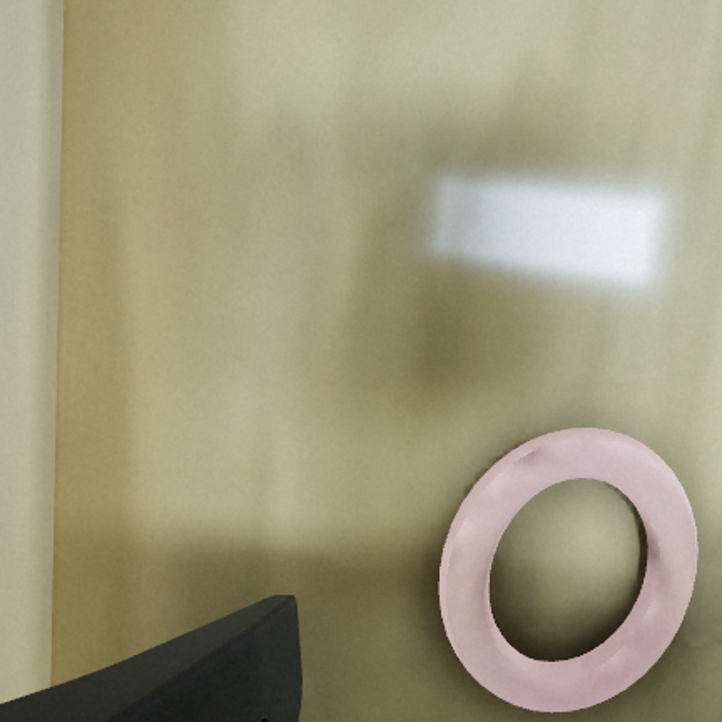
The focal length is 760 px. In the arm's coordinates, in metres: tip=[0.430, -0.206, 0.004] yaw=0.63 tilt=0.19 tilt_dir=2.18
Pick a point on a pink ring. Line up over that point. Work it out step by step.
Pink ring: at (669, 564)
Going straight down, the gripper lands at: (548, 555)
Error right in the image ≈ 0.018 m
Error up in the image ≈ 0.001 m
Image right, in the arm's axes = (cos(yaw), sin(yaw)) = (cos(0.63), sin(0.63)) = (0.808, 0.589)
Image up, in the arm's axes = (-sin(yaw), cos(yaw)) = (-0.589, 0.808)
Move = error right * image right + error up * image up = 0.018 * (0.808, 0.589) + 0.001 * (-0.589, 0.808) = (0.014, 0.011) m
Target = tip + move = (0.430, -0.206) + (0.014, 0.011) = (0.444, -0.195) m
Distance to move = sqrt(0.014^2 + 0.011^2) = 0.018 m
Lined up to begin with (within 0.02 m)? 0.018 < 0.02, so yes
